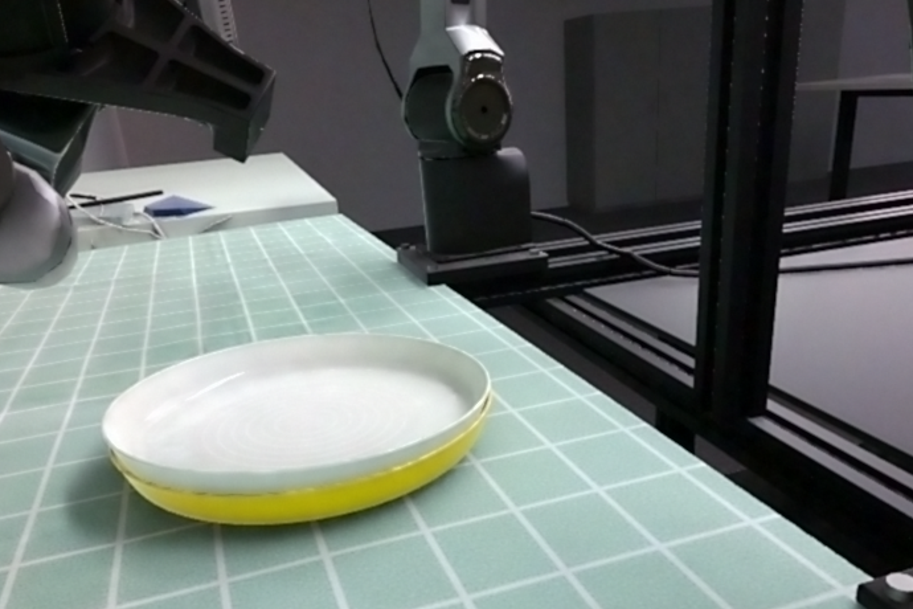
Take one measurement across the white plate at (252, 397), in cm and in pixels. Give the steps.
True size ≈ 18.3 cm
Opposite edges: (104, 440), (490, 385)
Size in the image = √((490 - 104)² + (440 - 385)²) = 390 px
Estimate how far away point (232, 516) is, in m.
0.309
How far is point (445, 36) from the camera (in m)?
0.629
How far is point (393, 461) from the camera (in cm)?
31.0
